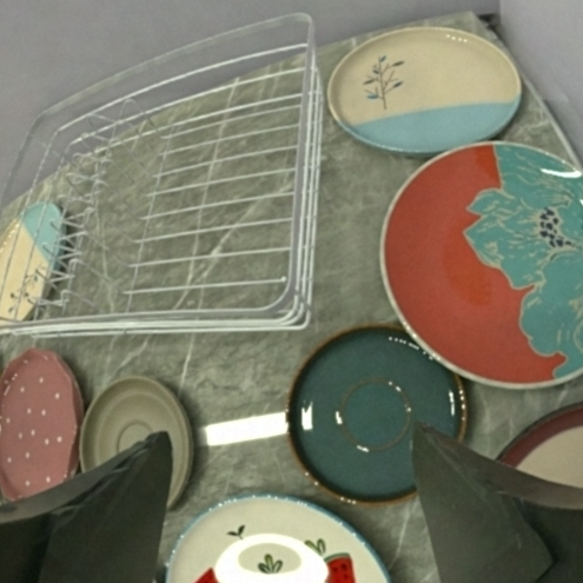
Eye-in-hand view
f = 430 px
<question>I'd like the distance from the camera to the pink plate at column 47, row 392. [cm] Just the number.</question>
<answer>44.8</answer>
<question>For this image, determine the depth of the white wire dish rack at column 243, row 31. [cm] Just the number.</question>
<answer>38.6</answer>
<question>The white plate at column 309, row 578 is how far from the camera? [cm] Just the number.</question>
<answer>28.3</answer>
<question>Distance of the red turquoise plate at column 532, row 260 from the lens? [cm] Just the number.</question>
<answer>31.1</answer>
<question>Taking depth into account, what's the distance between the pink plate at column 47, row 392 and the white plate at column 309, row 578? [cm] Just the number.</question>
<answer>36.4</answer>
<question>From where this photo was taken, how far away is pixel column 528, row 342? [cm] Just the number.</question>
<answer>28.9</answer>
